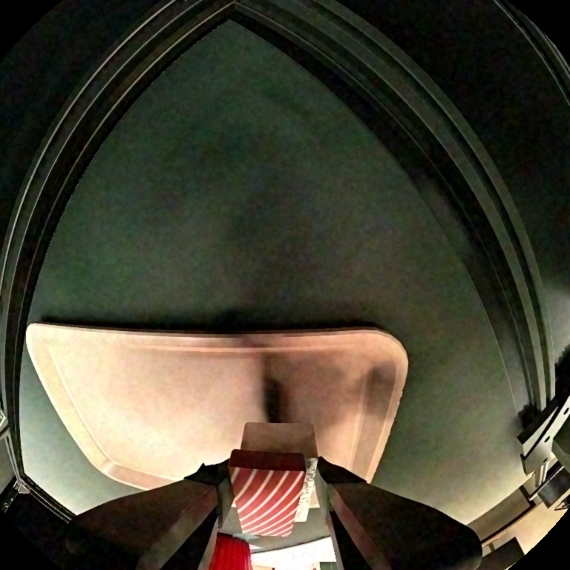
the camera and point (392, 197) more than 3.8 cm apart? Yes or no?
yes

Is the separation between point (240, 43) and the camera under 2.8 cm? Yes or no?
no

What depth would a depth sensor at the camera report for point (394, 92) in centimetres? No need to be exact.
about 6 cm

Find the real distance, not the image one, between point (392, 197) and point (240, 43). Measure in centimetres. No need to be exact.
about 9 cm

